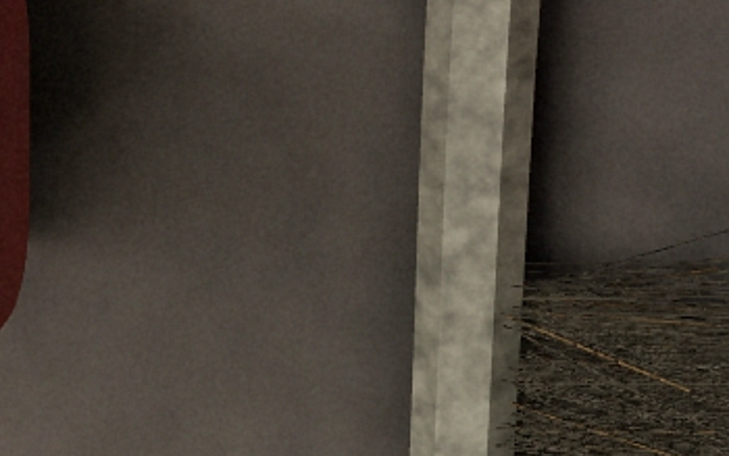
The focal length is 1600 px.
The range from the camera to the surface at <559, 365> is 0.174m.
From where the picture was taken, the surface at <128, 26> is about 0.182m away.
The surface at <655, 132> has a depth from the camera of 0.177m.
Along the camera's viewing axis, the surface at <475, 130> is 0.166m out.
